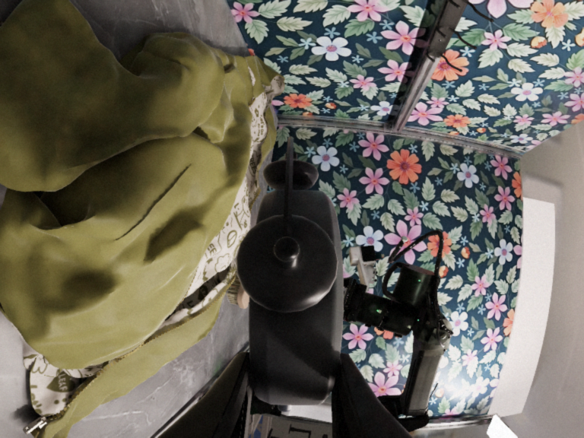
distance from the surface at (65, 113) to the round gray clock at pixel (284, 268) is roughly 14 cm
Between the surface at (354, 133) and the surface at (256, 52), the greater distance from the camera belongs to the surface at (354, 133).
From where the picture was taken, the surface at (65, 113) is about 10 cm away.
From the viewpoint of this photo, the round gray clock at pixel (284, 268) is 7 cm away.
